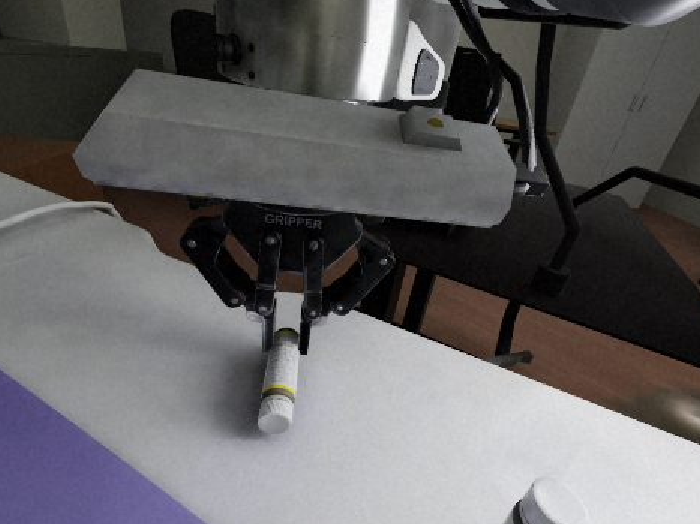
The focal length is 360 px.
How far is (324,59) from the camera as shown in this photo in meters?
0.14

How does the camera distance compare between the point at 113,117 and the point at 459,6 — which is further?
the point at 459,6

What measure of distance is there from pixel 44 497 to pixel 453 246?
0.47 m

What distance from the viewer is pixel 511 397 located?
0.29 m

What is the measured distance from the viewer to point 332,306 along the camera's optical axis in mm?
245

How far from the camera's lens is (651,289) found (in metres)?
0.48

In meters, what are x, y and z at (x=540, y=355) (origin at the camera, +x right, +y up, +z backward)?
(0.801, -0.394, -1.482)

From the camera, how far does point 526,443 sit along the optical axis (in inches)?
9.77

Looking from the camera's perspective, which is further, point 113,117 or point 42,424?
point 42,424

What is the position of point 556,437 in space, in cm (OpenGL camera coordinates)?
(15.1, -12.8, -25.6)

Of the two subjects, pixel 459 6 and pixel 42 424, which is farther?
pixel 42 424

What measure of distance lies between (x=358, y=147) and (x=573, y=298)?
415 millimetres

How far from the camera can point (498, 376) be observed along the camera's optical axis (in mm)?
305

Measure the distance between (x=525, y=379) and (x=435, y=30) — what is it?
0.42 meters

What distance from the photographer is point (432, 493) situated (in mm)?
208

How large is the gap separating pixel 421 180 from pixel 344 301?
143mm

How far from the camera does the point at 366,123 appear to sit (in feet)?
0.39

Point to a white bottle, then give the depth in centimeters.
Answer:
[284, 339], 26.7 centimeters
